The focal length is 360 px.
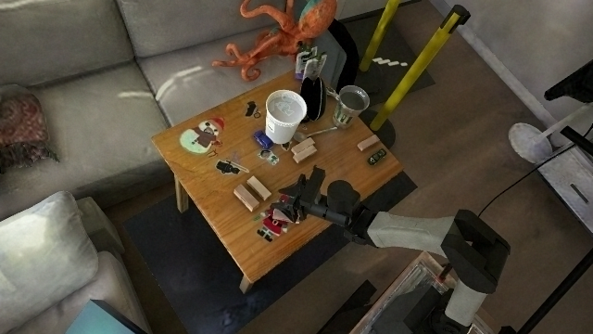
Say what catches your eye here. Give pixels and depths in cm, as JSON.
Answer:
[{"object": "barrier post", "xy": [380, 125], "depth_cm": 226.8}, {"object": "blue box", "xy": [130, 325], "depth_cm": 124.8}]

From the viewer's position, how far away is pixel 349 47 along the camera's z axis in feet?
6.704

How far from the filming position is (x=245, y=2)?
175.5 centimetres

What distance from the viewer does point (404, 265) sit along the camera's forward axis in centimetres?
201.2

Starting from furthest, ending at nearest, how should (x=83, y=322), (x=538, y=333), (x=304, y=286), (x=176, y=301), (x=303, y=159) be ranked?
(x=538, y=333)
(x=304, y=286)
(x=176, y=301)
(x=83, y=322)
(x=303, y=159)

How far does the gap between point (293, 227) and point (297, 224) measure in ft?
0.057

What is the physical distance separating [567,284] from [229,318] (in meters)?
1.104

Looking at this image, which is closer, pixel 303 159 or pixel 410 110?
pixel 303 159

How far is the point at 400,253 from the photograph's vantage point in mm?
2041

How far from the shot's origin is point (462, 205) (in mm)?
2280

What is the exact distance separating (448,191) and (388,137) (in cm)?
51.7

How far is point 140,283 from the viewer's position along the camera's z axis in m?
1.697

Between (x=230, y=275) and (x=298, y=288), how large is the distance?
540 millimetres

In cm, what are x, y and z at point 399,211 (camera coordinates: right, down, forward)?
(62.6, 26.7, 216.7)

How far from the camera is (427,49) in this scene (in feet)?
5.698

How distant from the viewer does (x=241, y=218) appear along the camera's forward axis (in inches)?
38.35

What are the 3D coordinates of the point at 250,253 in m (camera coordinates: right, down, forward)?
(-0.120, 0.227, 0.936)

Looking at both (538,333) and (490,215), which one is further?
(490,215)
